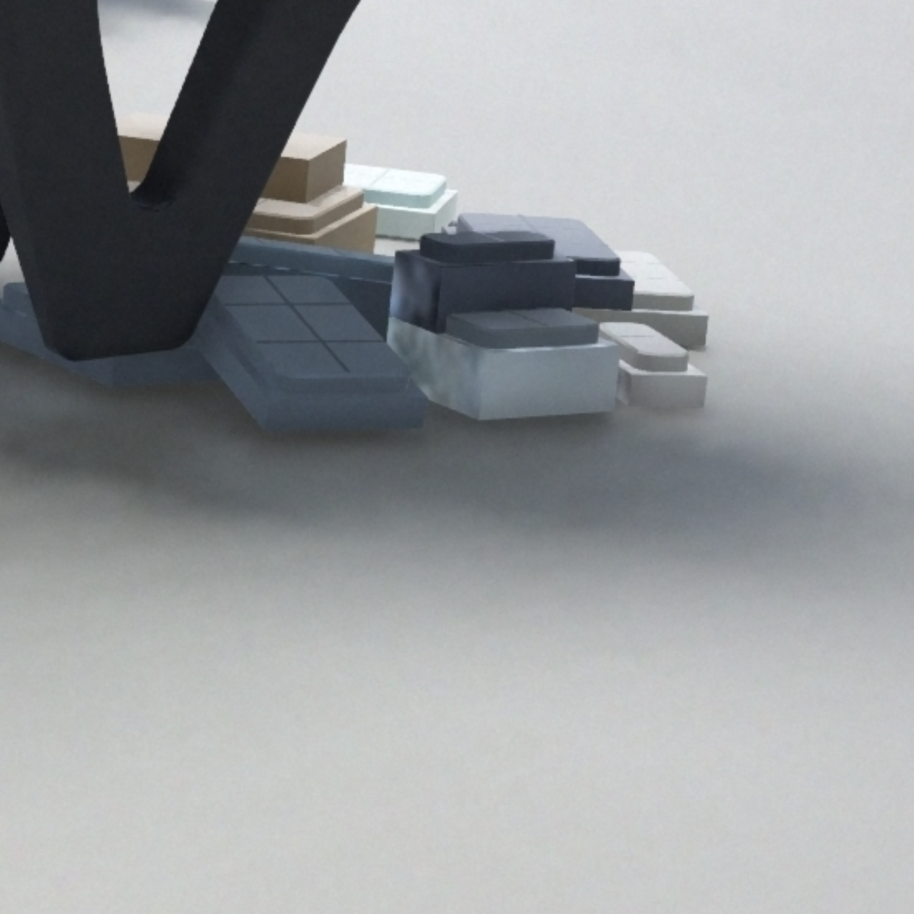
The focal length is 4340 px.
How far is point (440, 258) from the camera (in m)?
0.407
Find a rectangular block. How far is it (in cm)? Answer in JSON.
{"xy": [533, 372], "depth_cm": 40.3}
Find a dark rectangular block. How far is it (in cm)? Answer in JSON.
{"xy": [473, 260], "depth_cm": 40.7}
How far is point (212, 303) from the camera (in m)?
0.404
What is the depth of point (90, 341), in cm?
39.6
